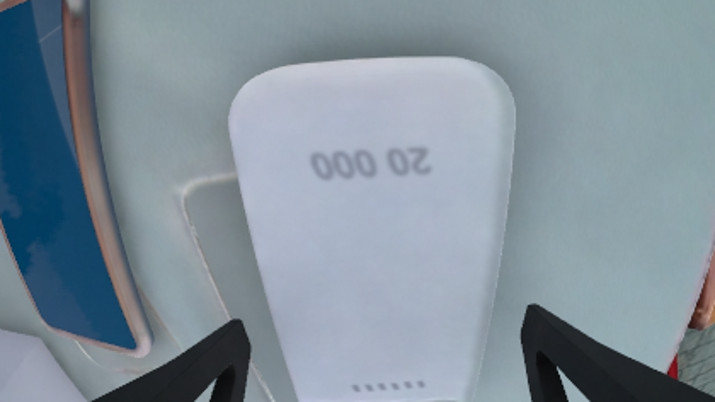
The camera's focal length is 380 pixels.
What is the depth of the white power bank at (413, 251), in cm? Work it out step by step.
Actual size ~ 6.7 cm
Endpoints: (253, 251), (501, 251)
Apparent size = 501 - 253 = 248 px
Distance = focal length * actual size / apparent size = 380 * 6.7 / 248 = 10.3 cm
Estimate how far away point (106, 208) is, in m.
0.12
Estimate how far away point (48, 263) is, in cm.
12.9
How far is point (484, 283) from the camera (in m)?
0.10
